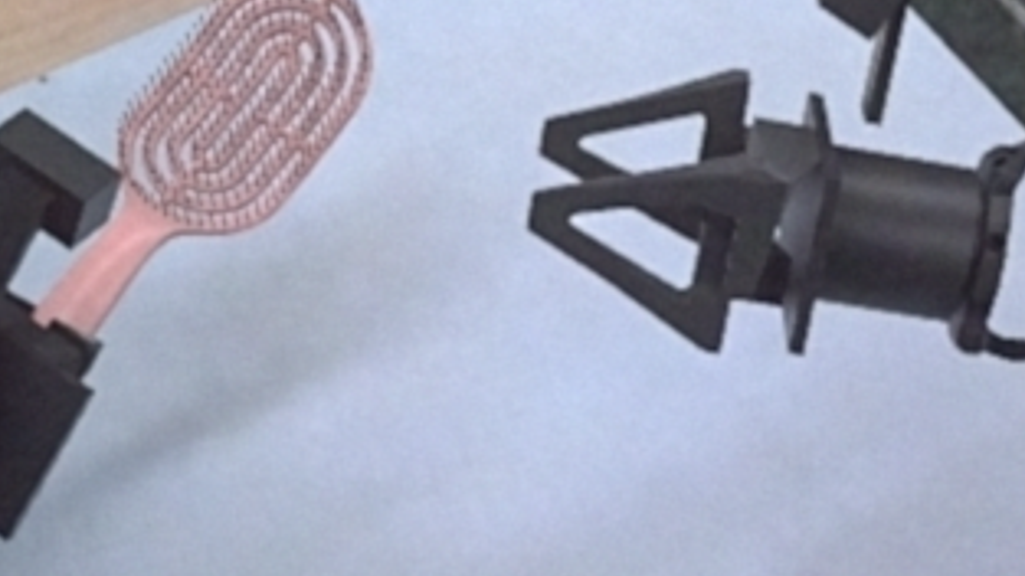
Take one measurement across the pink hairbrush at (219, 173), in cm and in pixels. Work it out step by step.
Real size ≈ 7.1 cm
Endpoints: (137, 107), (272, 215)
Size in the image = √((272 - 137)² + (215 - 107)²) = 173 px
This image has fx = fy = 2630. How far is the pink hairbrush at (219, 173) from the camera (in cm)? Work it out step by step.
Depth = focal length · real size / size in the image = 2630 · 7.1 / 173 = 107.9 cm
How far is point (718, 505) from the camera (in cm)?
113.6
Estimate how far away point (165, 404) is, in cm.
111.6
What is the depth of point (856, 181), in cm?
92.2
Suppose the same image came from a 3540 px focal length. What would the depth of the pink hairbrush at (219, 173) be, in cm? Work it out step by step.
Depth = focal length · real size / size in the image = 3540 · 7.1 / 173 = 145.3 cm
